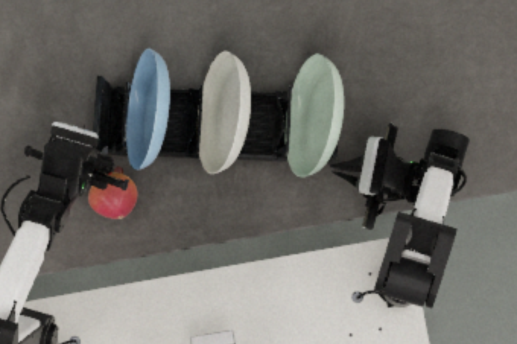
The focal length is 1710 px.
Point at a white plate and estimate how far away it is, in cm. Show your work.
Pixel: (219, 149)
Endpoints: (222, 170), (229, 51)
Size in the image = √((229 - 222)² + (170 - 51)²) = 119 px
Real size ≈ 19.7 cm
Distance = focal length × real size / size in the image = 1710 × 19.7 / 119 = 283.1 cm
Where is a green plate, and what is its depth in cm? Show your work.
Pixel: (309, 137)
Endpoints: (313, 174), (320, 54)
Size in the image = √((320 - 313)² + (174 - 54)²) = 120 px
Real size ≈ 19.9 cm
Distance = focal length × real size / size in the image = 1710 × 19.9 / 120 = 283.6 cm
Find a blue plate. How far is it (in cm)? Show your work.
Pixel: (146, 116)
Endpoints: (141, 168), (154, 50)
Size in the image = √((154 - 141)² + (168 - 50)²) = 119 px
Real size ≈ 18.8 cm
Distance = focal length × real size / size in the image = 1710 × 18.8 / 119 = 270.2 cm
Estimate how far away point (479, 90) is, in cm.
279.7
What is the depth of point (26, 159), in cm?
287.5
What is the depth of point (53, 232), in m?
2.577
